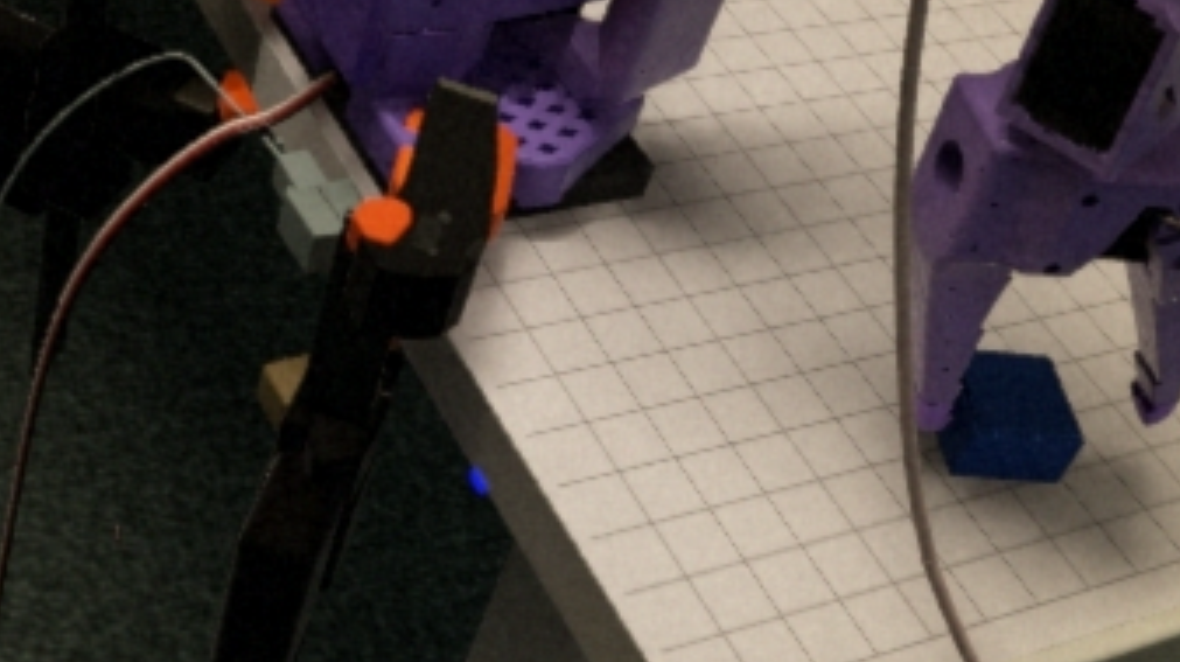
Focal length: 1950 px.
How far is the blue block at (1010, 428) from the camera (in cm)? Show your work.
Physical size: about 3.4 cm
Opposite edges: (1007, 479), (1016, 354)
Apparent size = sqrt((1016 - 1007)^2 + (479 - 354)^2) = 125 px
Distance = focal length * physical size / apparent size = 1950 * 3.4 / 125 = 53.0 cm
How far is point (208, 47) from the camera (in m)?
1.767
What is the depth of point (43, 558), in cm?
134.1
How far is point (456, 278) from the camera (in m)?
0.472
